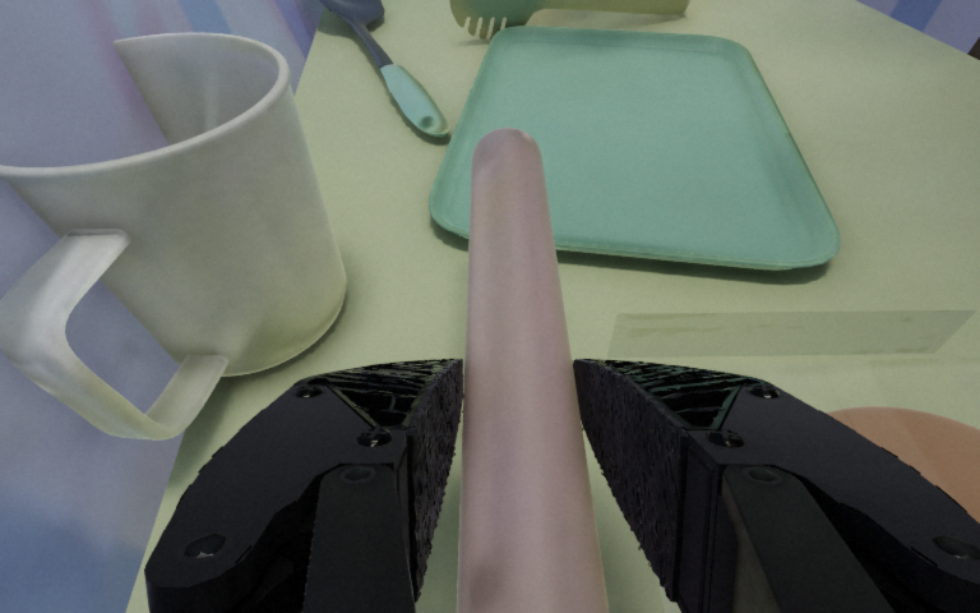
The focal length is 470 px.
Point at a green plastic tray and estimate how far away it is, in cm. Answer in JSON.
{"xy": [647, 176], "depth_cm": 29.7}
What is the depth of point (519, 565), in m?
0.086
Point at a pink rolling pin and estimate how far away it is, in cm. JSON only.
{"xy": [525, 517], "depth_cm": 9.1}
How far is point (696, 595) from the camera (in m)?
0.063
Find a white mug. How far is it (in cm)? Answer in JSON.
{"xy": [231, 243], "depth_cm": 15.5}
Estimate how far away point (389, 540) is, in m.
0.043
